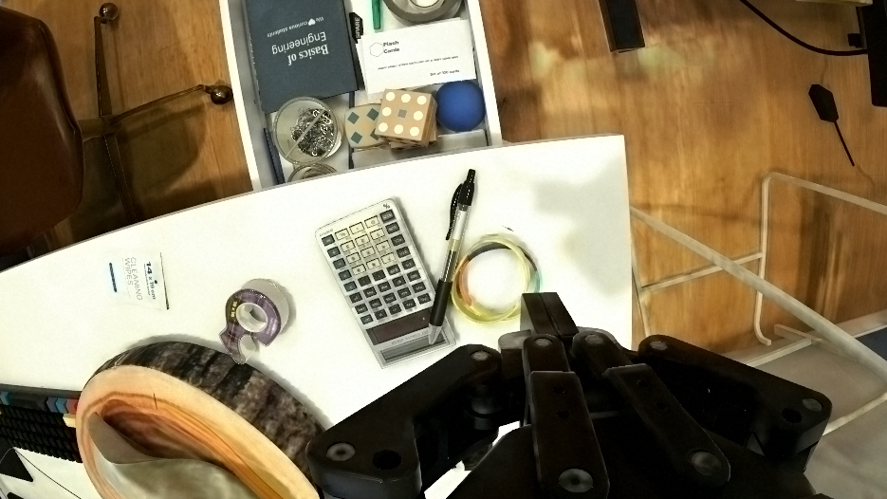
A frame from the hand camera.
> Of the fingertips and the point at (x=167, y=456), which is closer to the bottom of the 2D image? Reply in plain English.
The point at (x=167, y=456) is nearer the bottom of the 2D image than the fingertips.
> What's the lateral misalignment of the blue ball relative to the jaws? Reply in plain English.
The lateral move that lines the hand up with the blue ball is 30 mm left.
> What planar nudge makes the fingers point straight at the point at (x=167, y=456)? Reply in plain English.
The lateral and vertical move bringing the gripper in line with the point at (x=167, y=456) is 320 mm left and 224 mm down.
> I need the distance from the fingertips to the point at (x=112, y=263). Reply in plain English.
The distance separating the point at (x=112, y=263) from the fingertips is 426 mm.
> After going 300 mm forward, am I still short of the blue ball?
Yes
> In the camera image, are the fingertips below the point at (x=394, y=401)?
No.
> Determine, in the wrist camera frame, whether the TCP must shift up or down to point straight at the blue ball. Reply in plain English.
In this camera frame, the fingers aim at the blue ball once they move up.
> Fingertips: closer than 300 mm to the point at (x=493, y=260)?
Yes
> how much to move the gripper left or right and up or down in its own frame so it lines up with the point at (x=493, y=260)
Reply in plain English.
In gripper coordinates, pointing the fingers straight at the point at (x=493, y=260) calls for a shift of 4 mm right and 41 mm down.
